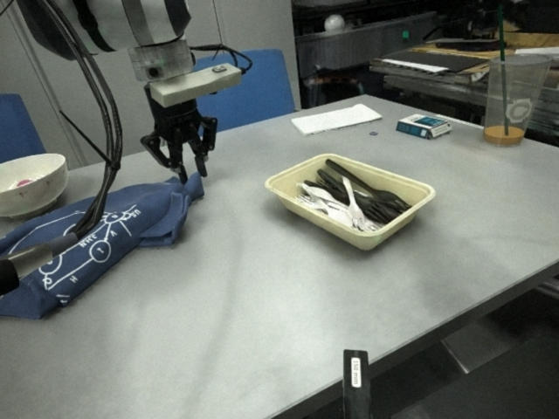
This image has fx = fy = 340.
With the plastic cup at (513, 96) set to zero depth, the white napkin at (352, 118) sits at 28.8 cm.
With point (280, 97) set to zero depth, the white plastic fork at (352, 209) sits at -68.6 cm.
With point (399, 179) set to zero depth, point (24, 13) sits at -14.6 cm.
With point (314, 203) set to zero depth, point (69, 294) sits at -11.5 cm.
